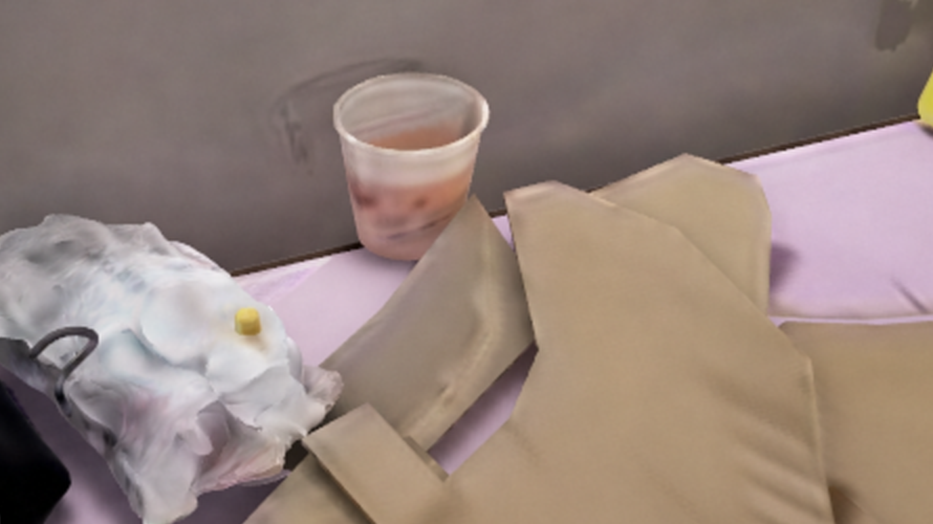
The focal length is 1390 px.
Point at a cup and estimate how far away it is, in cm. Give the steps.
Pixel: (397, 172)
Opposite edges: (409, 73), (409, 259)
Apparent size = 259 − 73 = 186 px
Physical size ≈ 8.9 cm
Distance = focal length × physical size / apparent size = 1390 × 8.9 / 186 = 66.5 cm
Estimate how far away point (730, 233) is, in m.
0.658
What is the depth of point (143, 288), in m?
0.538
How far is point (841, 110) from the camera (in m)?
0.837
